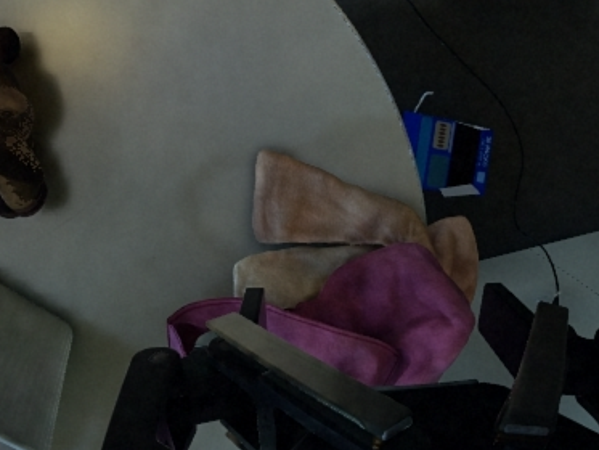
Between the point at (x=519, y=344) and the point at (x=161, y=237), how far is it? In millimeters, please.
283 mm
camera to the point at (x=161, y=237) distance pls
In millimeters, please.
335 mm
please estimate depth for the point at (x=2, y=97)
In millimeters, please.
226 mm
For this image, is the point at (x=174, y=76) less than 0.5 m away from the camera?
yes
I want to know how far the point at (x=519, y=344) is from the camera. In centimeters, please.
12.4 cm
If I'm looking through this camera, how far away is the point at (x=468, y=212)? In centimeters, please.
168.1 cm
